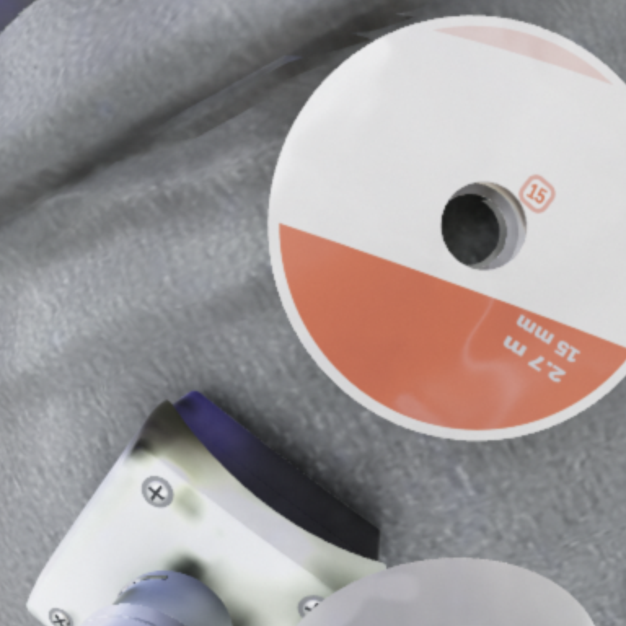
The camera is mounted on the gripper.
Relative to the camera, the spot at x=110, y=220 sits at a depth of 7.5 inches.
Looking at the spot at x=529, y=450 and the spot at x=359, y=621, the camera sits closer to the spot at x=359, y=621.
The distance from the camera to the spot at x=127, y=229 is 7.5 inches.
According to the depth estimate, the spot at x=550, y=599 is 2.9 inches from the camera.
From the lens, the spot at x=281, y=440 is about 7.7 inches away.
